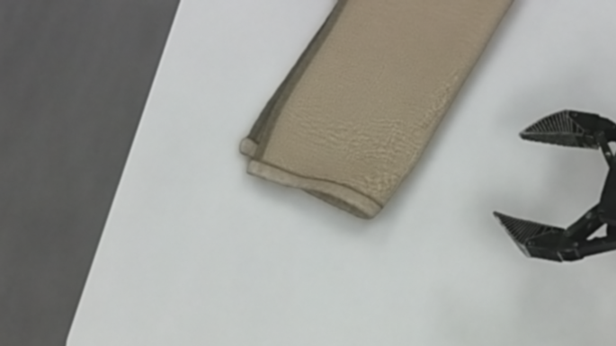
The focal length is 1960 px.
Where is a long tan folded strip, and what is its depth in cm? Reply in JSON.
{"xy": [343, 127], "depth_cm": 202.7}
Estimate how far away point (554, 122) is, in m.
1.91
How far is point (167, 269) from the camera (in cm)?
200.5
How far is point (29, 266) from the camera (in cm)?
287.7
